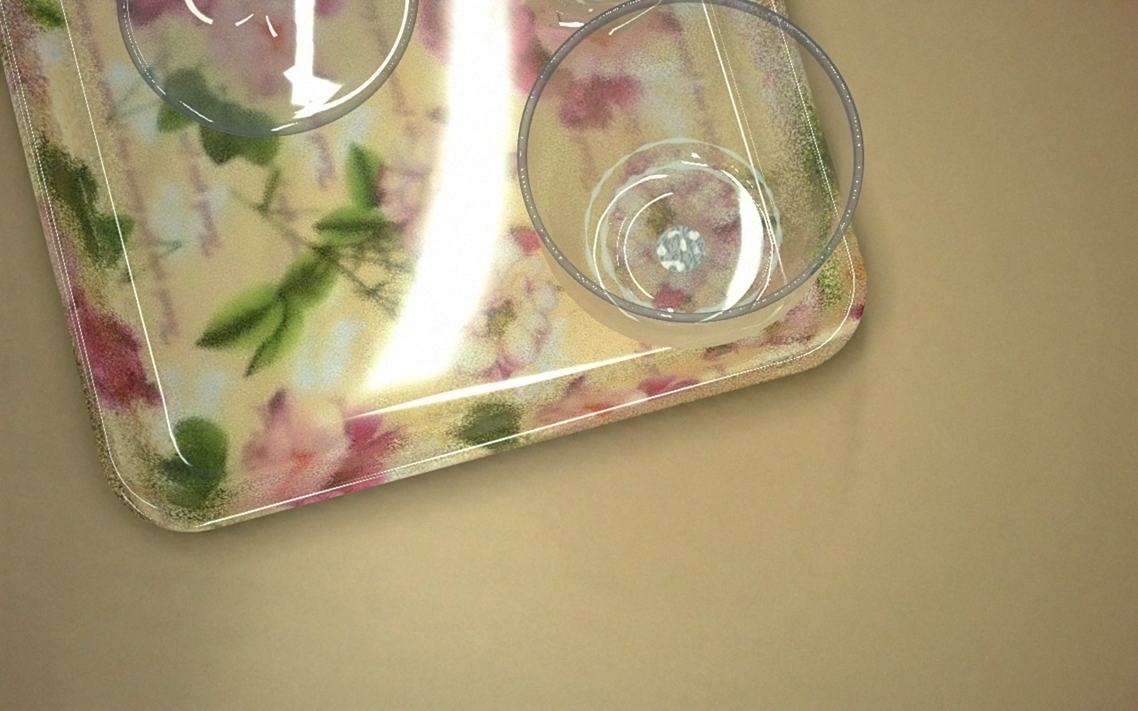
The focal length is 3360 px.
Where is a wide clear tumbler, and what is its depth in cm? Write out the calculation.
Location: (664, 189)
Opposite edges: (518, 174), (863, 174)
Size in pixels = 863 - 518 = 345 px
True size ≈ 8.4 cm
Distance = focal length × true size / size in pixels = 3360 × 8.4 / 345 = 81.8 cm
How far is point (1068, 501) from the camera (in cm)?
89.0
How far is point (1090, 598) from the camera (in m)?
0.883
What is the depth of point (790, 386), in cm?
89.8
